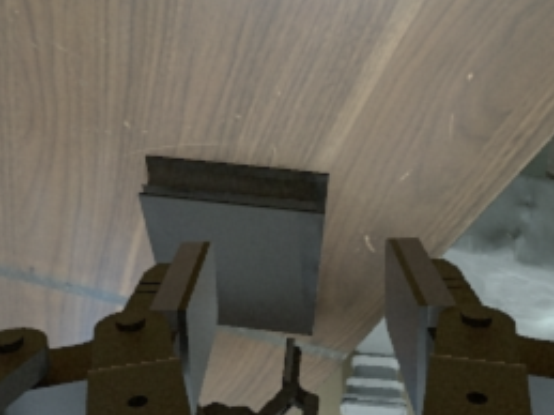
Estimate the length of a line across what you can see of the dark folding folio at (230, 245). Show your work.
Physical size ≈ 12.2 cm
Edge pixels: (148, 237), (320, 254)
Size in the image = √((320 - 148)² + (254 - 237)²) = 173 px
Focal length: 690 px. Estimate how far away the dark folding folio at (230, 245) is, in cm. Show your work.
Depth = focal length · physical size / size in the image = 690 · 12.2 / 173 = 48.7 cm
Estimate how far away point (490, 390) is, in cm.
8.2
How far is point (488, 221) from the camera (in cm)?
156.1
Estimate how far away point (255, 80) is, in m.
0.390
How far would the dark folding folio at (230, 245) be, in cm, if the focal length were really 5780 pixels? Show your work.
Depth = focal length · physical size / size in the image = 5780 · 12.2 / 173 = 407.6 cm
